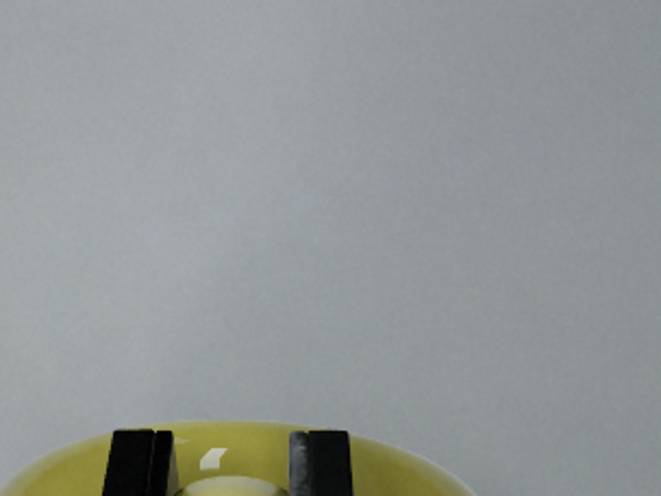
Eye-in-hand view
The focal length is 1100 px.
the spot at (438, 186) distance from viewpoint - 28.7 centimetres
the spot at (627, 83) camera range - 30.0 centimetres
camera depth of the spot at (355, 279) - 27.5 centimetres
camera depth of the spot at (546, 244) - 28.0 centimetres
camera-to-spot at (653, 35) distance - 30.7 centimetres
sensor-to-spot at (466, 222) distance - 28.2 centimetres
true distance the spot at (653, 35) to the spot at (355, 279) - 10.8 centimetres
